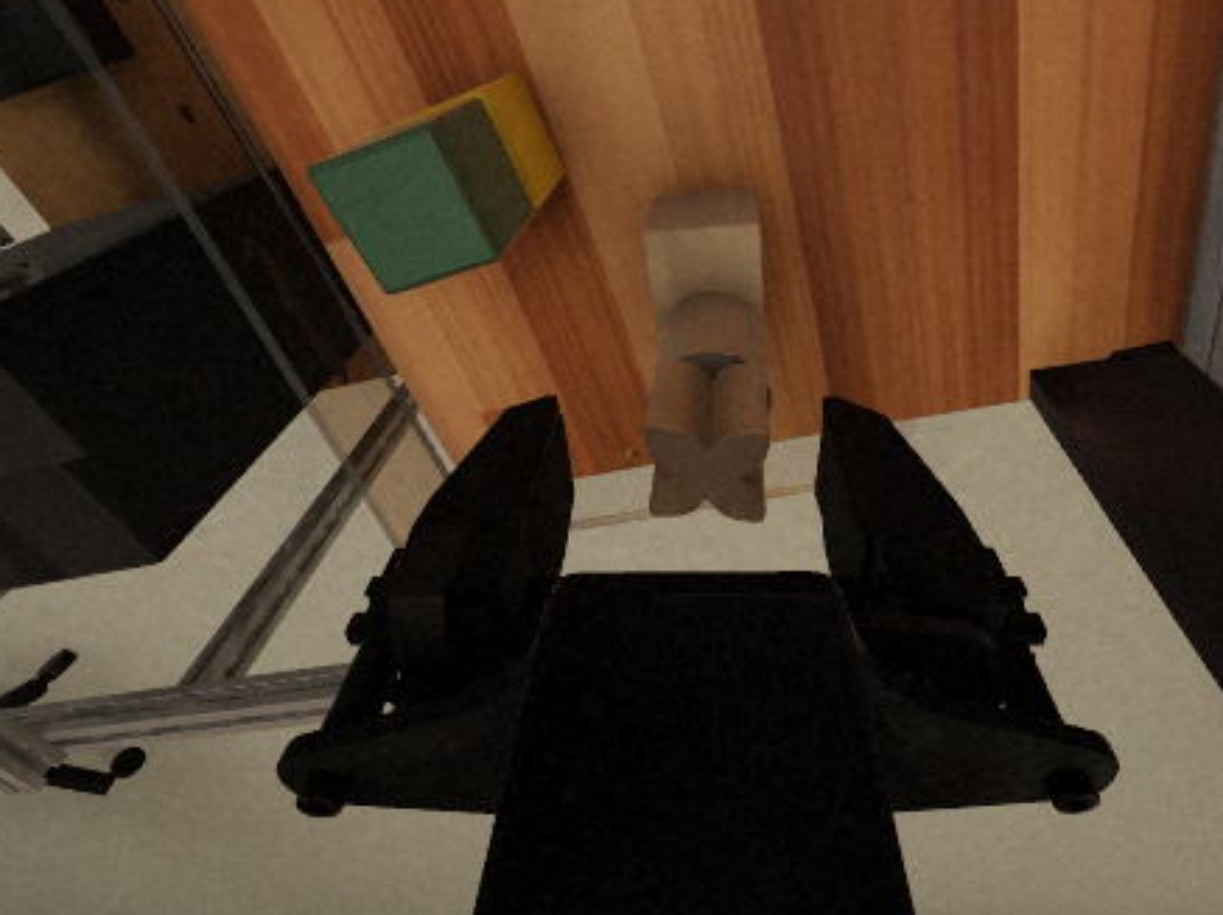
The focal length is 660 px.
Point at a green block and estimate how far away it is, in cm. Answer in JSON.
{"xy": [477, 205], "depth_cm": 12.8}
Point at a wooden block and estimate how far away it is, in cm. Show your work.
Position in the image: (723, 465)
Edges: (643, 437), (769, 443)
Size in pixels = √((769 − 643)² + (443 − 437)²) = 126 px
Physical size ≈ 2.4 cm
Distance from the camera = focal length × physical size ÷ size in pixels = 660 × 2.4 ÷ 126 = 12.6 cm
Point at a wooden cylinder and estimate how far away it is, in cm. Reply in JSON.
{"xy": [712, 325], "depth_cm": 15.2}
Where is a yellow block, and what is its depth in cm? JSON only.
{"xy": [510, 102], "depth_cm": 15.7}
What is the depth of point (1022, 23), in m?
0.159
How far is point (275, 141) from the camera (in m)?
0.181
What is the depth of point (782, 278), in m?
0.197
